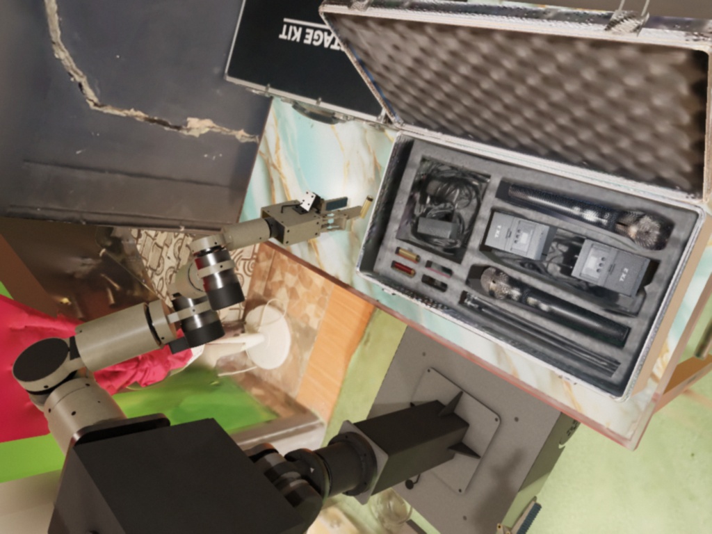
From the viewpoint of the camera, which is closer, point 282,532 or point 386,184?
point 282,532

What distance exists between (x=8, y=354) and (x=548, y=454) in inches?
53.39

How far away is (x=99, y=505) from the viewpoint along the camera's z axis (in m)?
0.812

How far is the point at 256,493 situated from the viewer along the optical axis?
929 millimetres

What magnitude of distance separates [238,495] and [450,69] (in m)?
0.727

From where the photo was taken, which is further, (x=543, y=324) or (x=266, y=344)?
(x=266, y=344)

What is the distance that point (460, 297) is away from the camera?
0.958 meters

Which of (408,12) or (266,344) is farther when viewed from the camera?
(266,344)

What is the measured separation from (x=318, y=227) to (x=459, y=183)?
10.45 inches

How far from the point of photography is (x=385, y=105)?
3.092 feet

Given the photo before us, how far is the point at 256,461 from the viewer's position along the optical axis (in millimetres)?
1082

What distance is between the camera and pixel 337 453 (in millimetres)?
1183

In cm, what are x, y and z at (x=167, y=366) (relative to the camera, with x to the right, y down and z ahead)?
(-53.8, 28.3, 160.3)

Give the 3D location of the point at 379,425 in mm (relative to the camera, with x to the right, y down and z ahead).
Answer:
(57, 378, 1335)

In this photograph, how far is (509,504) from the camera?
57.17 inches

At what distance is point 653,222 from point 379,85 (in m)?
0.460

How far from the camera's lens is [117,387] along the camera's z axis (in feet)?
4.987

